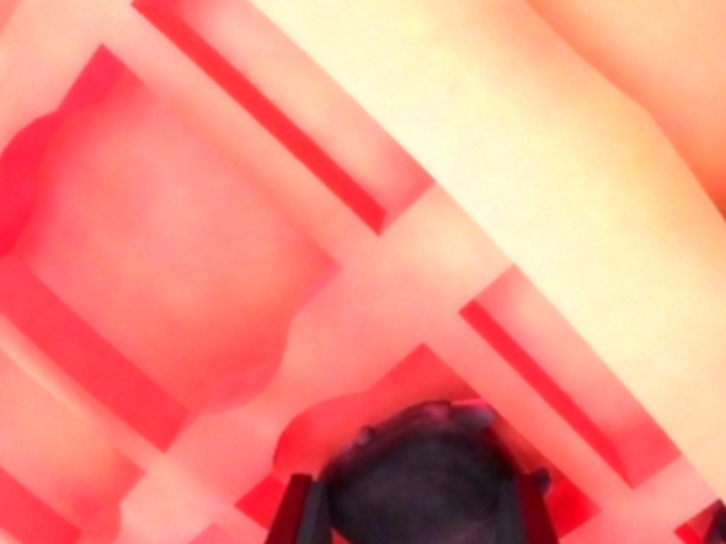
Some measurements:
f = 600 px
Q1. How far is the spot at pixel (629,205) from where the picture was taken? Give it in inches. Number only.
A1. 2

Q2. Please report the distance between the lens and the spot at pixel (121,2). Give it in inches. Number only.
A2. 4

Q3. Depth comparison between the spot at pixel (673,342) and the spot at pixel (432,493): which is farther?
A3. spot at pixel (432,493)

